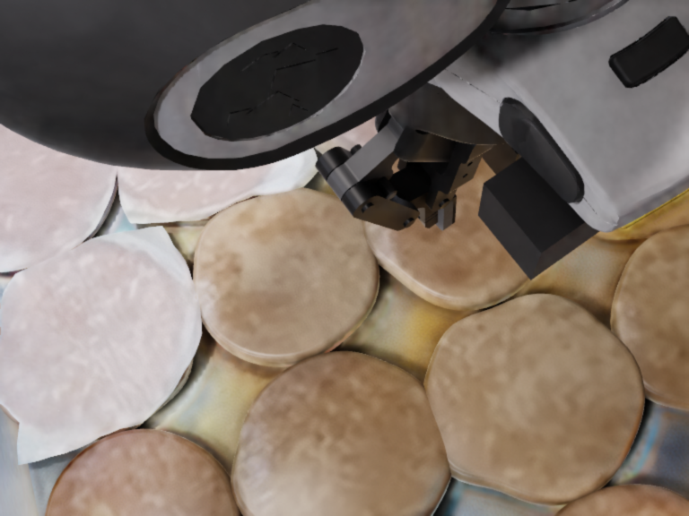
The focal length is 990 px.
### The cooked patty seen at 541,413 is how far from the camera (cm)? Roughly is fine.
About 46 cm

### What is the distance between the camera and the paper-covered raw patty seen at 73,362 (cm)? Roughly is fine.
About 50 cm

### Need depth of the spot at 556,161 from the camera. Report lengths in cm. Roughly is fine.
About 25 cm

### Range to the spot at 140,215 (cm)? Roughly is fine.
About 53 cm

